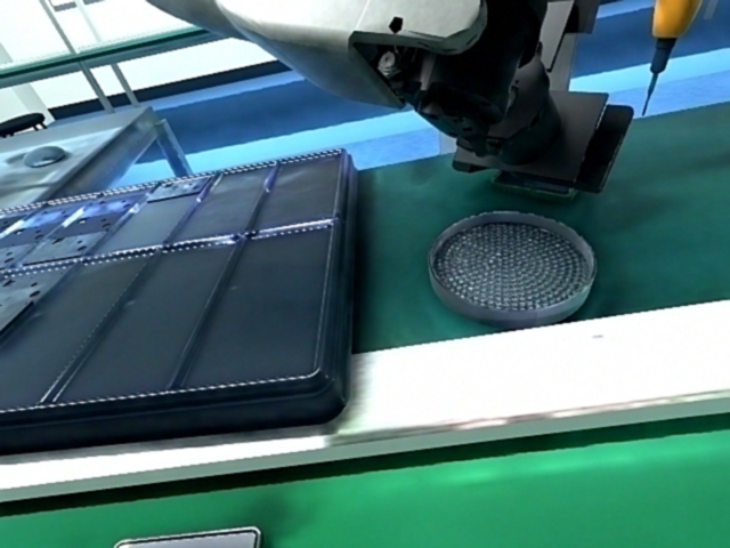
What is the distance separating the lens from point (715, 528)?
162mm

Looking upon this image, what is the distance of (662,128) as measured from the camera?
42.3 cm

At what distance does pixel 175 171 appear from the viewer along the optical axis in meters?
1.122

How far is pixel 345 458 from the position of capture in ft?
0.691

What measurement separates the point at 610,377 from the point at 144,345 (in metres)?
0.285

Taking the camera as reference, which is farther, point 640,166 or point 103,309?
point 640,166

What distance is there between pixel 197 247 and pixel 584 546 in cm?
34.0

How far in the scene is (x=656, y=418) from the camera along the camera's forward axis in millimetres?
196

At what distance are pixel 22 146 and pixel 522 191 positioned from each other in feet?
3.914

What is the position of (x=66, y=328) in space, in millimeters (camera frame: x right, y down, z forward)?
(-224, 41, 278)

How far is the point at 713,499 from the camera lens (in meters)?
0.169

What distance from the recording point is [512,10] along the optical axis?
17.7cm

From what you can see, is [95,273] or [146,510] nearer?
[146,510]

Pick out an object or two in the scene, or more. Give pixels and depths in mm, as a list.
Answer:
- electric screwdriver (670, 15): 274 mm
- dark parts tray (229, 279): 290 mm
- round grey dimpled disc (550, 290): 261 mm

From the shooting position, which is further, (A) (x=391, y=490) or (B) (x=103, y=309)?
(B) (x=103, y=309)

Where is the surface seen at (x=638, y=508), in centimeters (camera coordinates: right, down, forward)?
(12.7, 10.9, 17.1)

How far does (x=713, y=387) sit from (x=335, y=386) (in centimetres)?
19.3

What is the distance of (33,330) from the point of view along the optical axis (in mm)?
283
